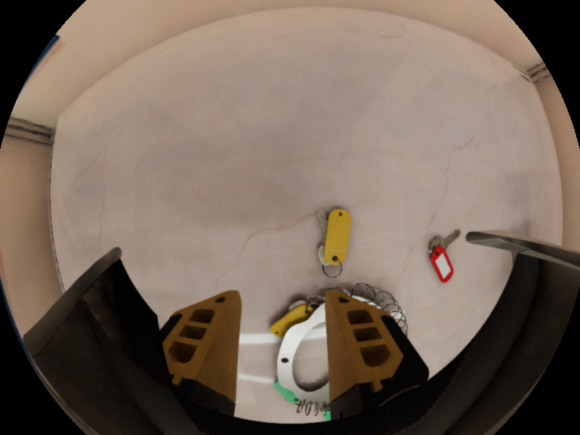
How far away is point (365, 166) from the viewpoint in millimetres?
182

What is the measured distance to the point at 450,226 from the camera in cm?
18.2

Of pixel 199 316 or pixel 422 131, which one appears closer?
pixel 199 316

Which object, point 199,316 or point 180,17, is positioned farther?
point 180,17

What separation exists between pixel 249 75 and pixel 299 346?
295mm

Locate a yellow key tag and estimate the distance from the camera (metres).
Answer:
(332, 232), 0.179 metres

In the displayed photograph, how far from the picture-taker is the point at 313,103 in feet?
0.59

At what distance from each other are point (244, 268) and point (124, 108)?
0.26 m

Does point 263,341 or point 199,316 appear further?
point 263,341

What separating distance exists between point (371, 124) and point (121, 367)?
222 millimetres

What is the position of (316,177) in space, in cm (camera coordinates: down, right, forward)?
(-3.6, 2.4, 18.4)

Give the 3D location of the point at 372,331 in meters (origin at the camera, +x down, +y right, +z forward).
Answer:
(0.048, 0.035, 0.073)

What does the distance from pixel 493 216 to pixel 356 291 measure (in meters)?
0.22

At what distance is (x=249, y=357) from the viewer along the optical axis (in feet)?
0.63

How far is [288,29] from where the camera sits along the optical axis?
17.7cm

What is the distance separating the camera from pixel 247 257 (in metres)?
0.19

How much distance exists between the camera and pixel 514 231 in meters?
0.18

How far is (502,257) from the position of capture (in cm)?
18.2

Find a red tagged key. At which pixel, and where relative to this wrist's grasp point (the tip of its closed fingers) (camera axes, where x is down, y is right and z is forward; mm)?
(437, 263), offset (5, 165, 71)
